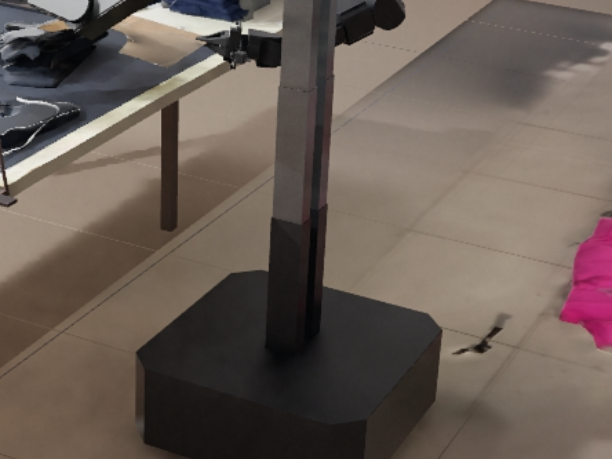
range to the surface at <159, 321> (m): 4.2
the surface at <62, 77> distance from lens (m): 3.6
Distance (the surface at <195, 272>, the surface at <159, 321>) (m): 0.3
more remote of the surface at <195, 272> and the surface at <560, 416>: surface at <195, 272>
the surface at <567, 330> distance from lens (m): 4.3
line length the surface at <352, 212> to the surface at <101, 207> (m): 0.8
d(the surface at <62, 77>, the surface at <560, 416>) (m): 1.5
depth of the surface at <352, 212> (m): 5.0
